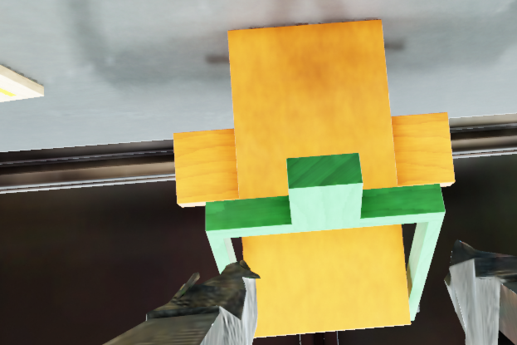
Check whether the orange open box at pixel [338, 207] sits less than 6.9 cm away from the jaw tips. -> yes
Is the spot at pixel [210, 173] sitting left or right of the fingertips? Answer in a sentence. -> I'm going with left.
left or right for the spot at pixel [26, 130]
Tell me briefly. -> Left, that's it.
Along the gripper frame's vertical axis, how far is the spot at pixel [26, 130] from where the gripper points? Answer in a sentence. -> It's 5.8 cm down.
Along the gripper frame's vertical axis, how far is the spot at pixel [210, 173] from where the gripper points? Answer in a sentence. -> It's 3.3 cm down in the gripper's frame.
